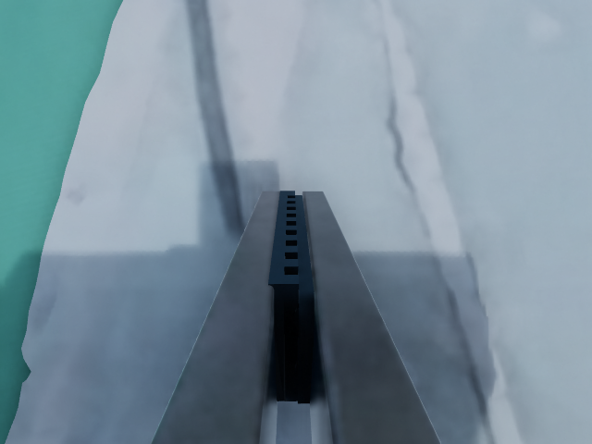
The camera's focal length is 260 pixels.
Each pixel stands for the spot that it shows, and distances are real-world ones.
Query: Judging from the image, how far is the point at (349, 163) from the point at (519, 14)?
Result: 0.10 m
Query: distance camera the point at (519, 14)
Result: 0.11 m
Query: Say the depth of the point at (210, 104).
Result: 0.10 m
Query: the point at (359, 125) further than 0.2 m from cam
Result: no
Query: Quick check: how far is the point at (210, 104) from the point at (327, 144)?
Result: 0.05 m
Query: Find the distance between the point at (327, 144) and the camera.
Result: 0.10 m
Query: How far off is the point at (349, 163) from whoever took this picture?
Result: 0.10 m
